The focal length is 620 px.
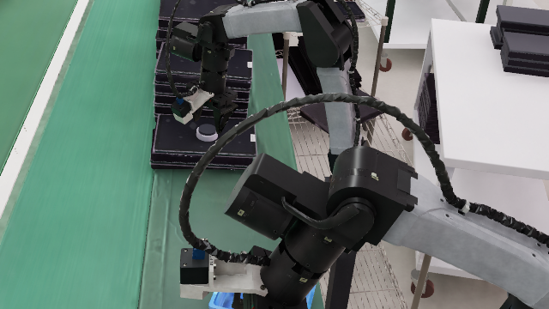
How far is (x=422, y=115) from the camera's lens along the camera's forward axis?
2.684 m

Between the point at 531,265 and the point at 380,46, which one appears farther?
the point at 380,46

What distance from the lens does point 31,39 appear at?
1.987m

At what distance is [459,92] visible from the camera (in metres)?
2.112

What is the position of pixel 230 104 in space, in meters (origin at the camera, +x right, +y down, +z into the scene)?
(-0.098, -0.112, 1.380)

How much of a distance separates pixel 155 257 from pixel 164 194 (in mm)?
195

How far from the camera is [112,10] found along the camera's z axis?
2.196 metres

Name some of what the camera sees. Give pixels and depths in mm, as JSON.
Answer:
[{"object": "small tape roll", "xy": [203, 131], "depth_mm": 1469}]

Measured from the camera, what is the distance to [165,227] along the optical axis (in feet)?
4.247

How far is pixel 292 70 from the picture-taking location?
3078 mm

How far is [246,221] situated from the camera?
0.607 meters

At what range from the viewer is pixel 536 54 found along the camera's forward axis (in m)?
2.179

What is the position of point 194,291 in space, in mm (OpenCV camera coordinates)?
(-84, 142, 645)

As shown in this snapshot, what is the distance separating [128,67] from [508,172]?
1160 mm

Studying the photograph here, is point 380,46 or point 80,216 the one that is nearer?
point 80,216

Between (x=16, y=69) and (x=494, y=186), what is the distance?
1.755 metres

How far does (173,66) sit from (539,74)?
1387 mm

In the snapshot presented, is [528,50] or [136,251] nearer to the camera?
[136,251]
